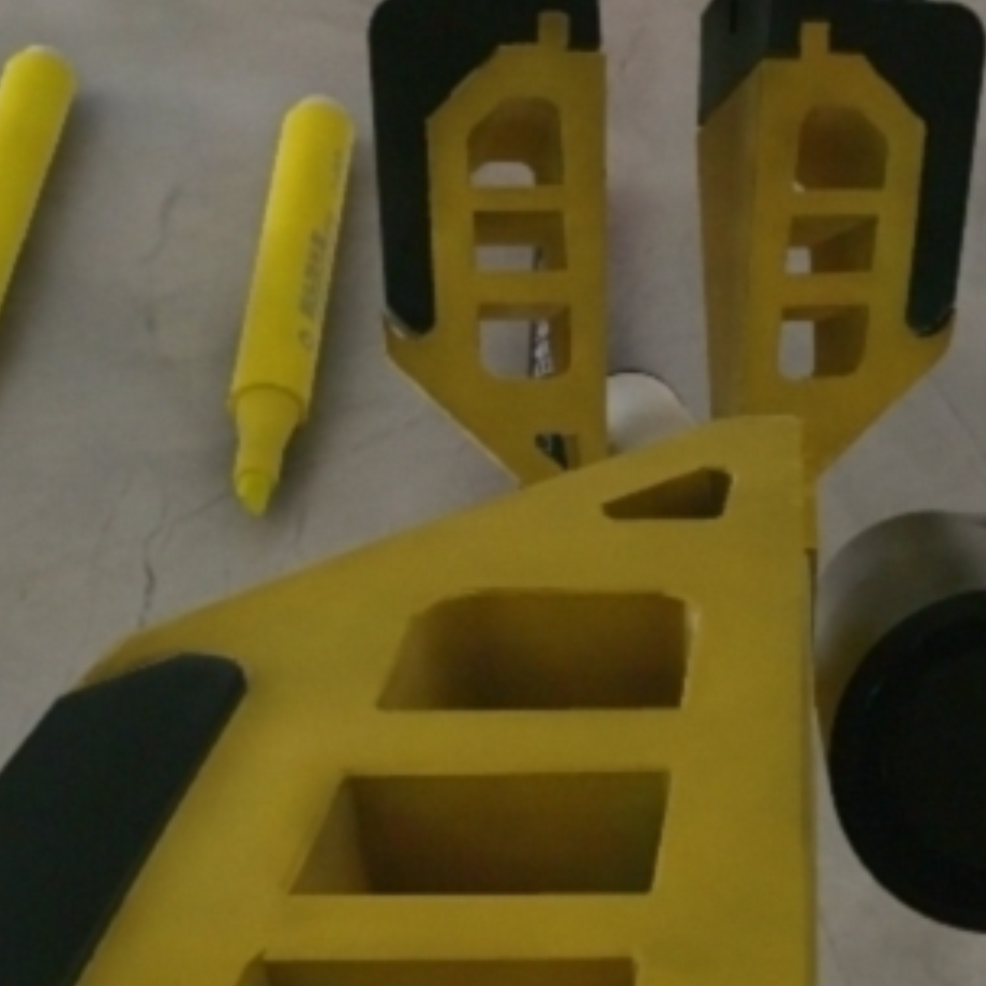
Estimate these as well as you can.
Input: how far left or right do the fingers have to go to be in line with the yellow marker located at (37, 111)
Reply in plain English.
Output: I'd say 17.1 cm to the left.
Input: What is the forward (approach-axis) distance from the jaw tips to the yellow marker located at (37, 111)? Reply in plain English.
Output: Close to 30.3 cm.
